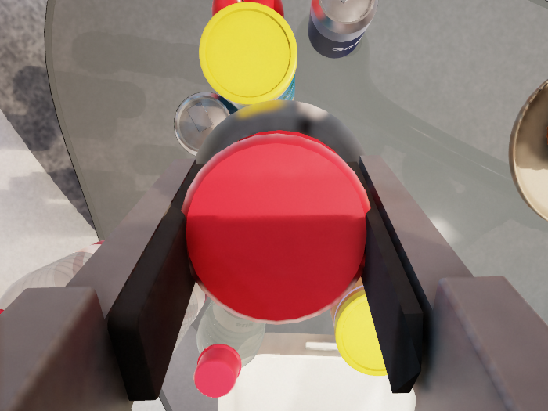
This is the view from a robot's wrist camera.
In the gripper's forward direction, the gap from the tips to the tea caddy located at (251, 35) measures 229 millimetres.
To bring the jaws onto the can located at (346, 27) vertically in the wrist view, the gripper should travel 12 millimetres up.
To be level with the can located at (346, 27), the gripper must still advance 323 millimetres.
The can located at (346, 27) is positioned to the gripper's right.
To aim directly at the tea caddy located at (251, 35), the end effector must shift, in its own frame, up.
